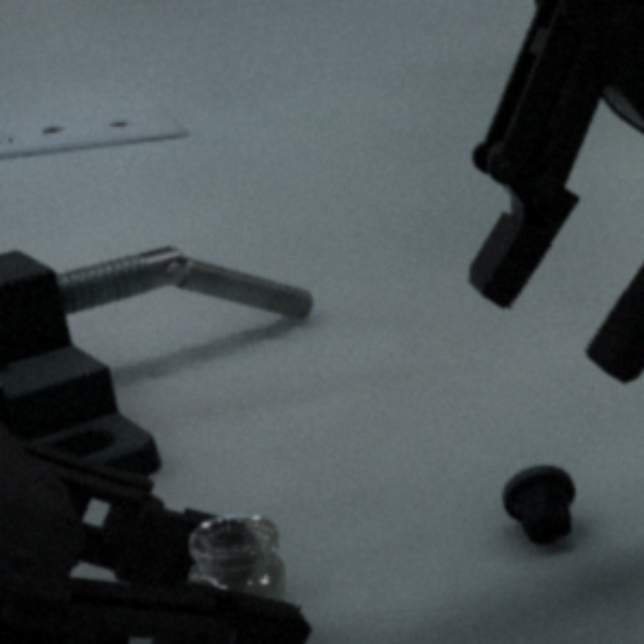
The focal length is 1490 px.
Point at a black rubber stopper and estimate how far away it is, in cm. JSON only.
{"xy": [546, 518], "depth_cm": 37.4}
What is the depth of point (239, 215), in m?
0.633
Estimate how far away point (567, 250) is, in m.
0.589
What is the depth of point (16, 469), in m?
0.319
